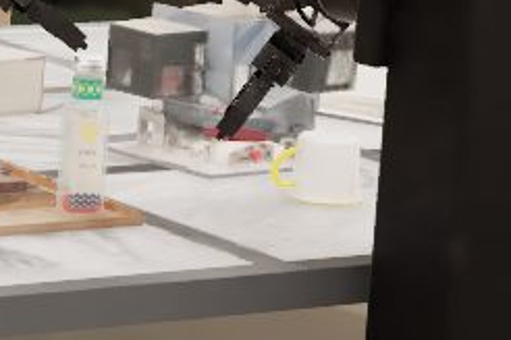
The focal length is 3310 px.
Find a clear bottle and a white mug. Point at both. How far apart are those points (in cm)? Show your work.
Clear bottle: pixel (90, 135), depth ≈ 430.7 cm
White mug: pixel (329, 183), depth ≈ 451.7 cm
Gap in the image plane ≈ 33.9 cm
Depth gap = 451.7 − 430.7 = 21.0 cm
Straight-line distance = √(gap in the image plane² + depth gap²) = √(33.9² + 21.0²) = 39.9 cm
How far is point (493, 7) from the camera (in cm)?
392.1
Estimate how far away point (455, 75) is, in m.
3.943
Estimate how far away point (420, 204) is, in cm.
401.3
